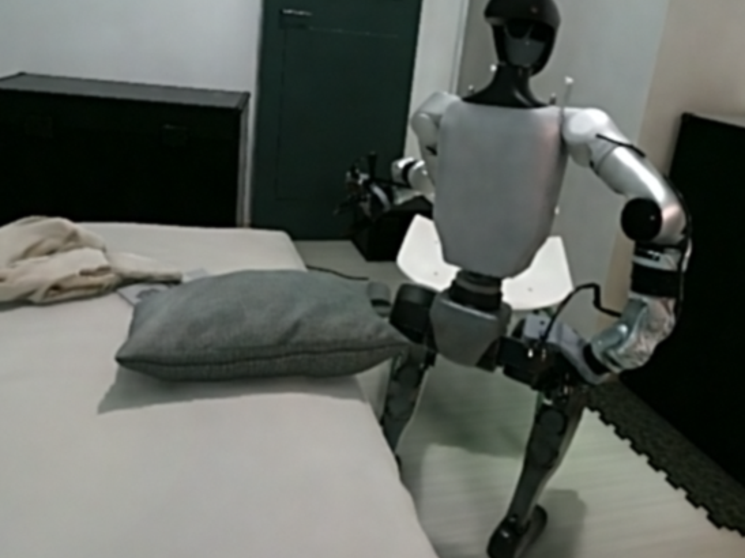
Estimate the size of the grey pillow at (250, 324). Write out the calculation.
True size ~ 39.4 cm
Opposite edges: (128, 329), (385, 319)
Size in the image = sqrt((385 - 128)**2 + (329 - 319)**2) = 257 px
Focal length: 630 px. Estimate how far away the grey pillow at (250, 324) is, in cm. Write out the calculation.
Distance from the camera = focal length * true size / size in the image = 630 * 39.4 / 257 = 96.6 cm
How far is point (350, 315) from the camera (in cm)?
99.4
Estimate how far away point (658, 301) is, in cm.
85.2
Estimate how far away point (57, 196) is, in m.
2.139
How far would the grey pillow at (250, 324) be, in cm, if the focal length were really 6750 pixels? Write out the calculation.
Distance from the camera = focal length * true size / size in the image = 6750 * 39.4 / 257 = 1034.8 cm
